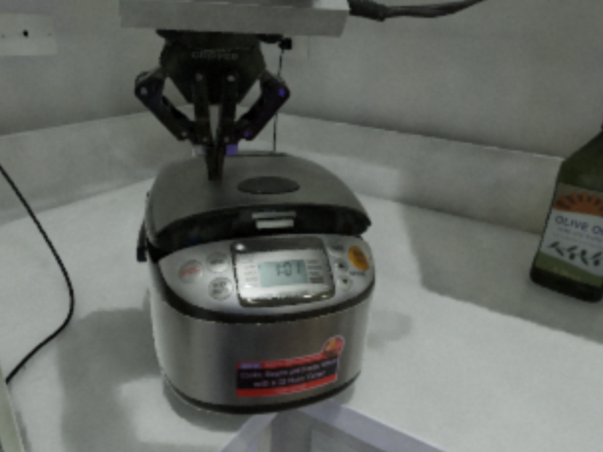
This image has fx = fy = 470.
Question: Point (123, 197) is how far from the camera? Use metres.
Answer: Depth: 1.029 m.

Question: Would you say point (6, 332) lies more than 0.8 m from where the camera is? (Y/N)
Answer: N

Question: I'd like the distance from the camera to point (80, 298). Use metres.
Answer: I'd estimate 0.655 m.

